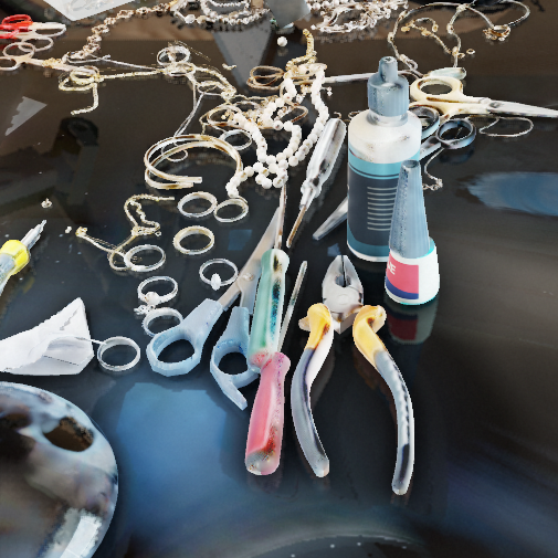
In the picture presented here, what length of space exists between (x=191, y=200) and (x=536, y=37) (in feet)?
1.027

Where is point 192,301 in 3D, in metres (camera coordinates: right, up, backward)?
(-0.050, -0.013, -0.596)

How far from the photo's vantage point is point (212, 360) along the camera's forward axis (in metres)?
0.544

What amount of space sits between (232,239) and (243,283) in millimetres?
48

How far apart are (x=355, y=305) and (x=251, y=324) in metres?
0.058

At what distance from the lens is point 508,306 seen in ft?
1.890

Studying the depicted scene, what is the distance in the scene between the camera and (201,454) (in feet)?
1.652

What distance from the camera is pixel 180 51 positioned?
0.832 metres

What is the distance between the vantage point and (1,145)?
0.744 meters

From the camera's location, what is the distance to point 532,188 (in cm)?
66.1

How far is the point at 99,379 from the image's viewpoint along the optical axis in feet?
1.801

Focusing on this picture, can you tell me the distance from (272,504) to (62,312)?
0.614 feet

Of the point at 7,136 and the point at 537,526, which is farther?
the point at 7,136

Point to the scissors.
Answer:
(427,145)

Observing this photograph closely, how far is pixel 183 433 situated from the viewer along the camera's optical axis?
51.5 cm

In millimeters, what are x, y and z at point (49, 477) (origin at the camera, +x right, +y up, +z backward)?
(-104, -90, -460)
